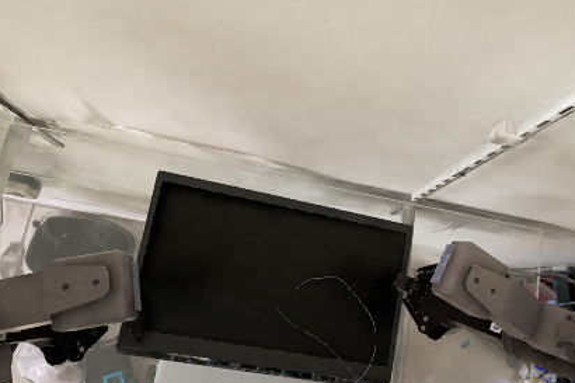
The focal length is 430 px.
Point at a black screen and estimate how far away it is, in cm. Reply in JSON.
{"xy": [269, 267], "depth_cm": 54.7}
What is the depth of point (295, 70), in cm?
32.7
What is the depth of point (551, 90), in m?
0.300
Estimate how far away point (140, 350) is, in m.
0.505
